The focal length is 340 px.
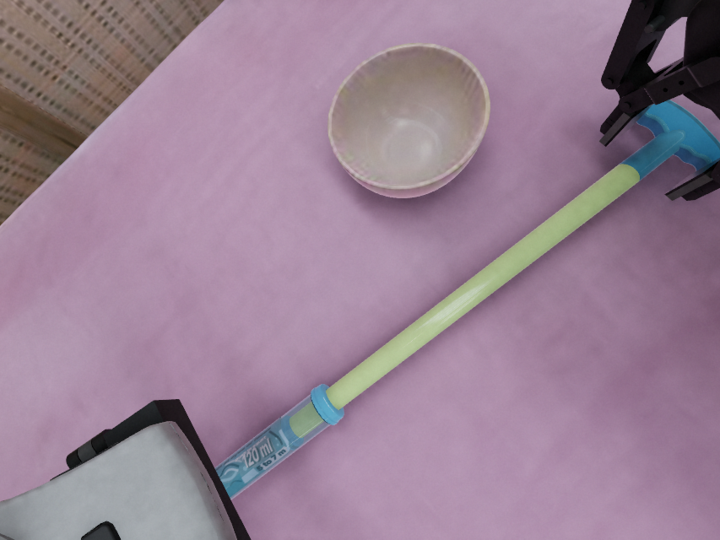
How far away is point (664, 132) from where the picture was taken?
0.262m

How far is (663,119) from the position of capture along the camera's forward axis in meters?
0.262

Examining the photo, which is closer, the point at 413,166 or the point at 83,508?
the point at 83,508

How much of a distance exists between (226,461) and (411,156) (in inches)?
11.96

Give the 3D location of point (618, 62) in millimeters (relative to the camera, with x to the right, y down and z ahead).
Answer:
(155, -126, 218)

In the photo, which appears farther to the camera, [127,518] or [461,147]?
[461,147]

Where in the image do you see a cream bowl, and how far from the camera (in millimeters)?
[410,106], 313 millimeters

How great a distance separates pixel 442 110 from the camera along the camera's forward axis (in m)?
0.303

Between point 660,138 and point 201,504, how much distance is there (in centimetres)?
35.4

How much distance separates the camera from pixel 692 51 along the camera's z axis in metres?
0.185

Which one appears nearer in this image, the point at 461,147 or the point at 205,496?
the point at 205,496

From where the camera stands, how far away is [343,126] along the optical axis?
0.962 feet

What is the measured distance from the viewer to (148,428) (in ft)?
0.418

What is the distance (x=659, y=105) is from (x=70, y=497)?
40.3cm

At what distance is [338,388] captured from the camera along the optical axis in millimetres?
268

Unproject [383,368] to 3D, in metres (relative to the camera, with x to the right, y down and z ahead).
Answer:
(0.017, 0.075, 0.265)

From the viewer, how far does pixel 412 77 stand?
11.59 inches

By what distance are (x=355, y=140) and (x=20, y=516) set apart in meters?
0.303
